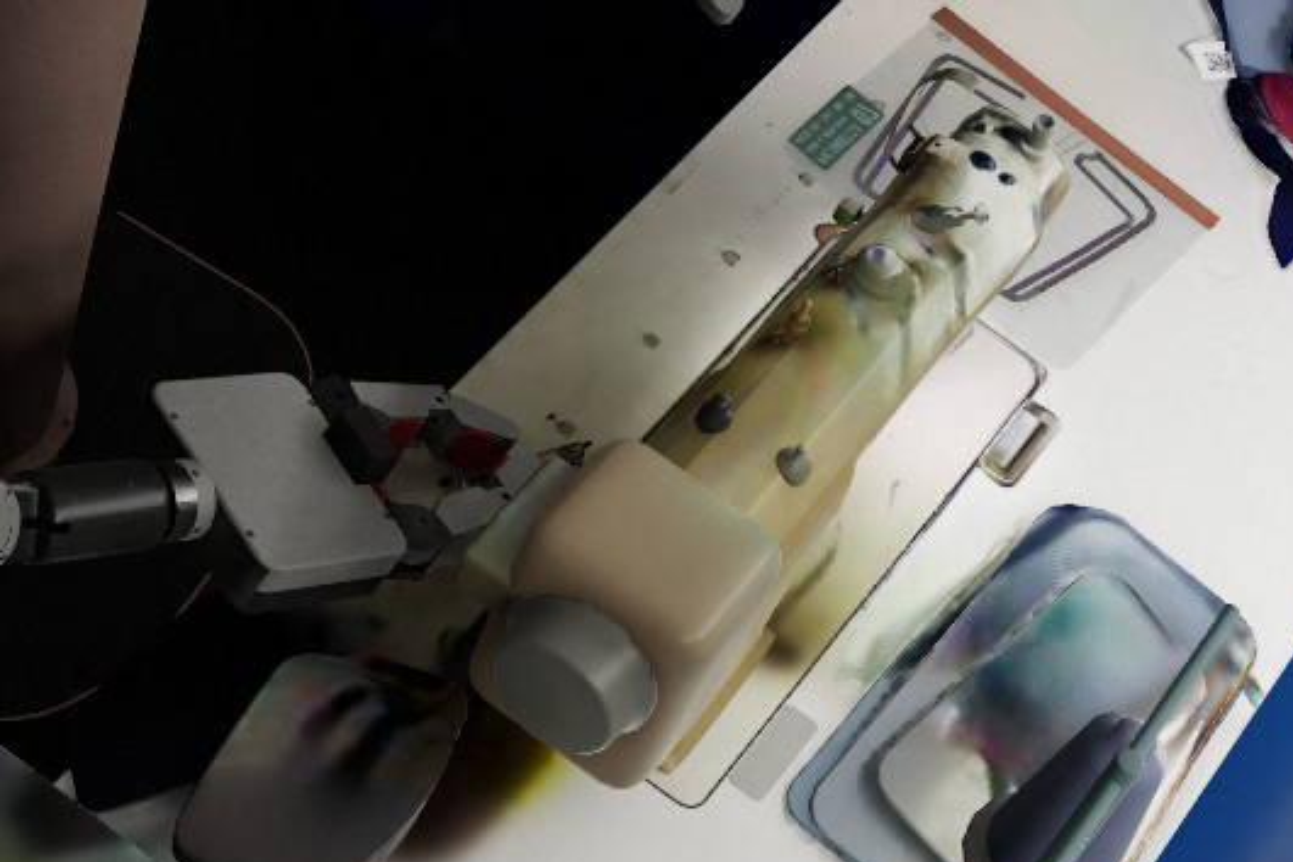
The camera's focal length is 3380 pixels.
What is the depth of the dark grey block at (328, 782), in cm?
191.3
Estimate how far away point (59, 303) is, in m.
2.477
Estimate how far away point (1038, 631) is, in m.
2.164
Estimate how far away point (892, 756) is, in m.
2.076
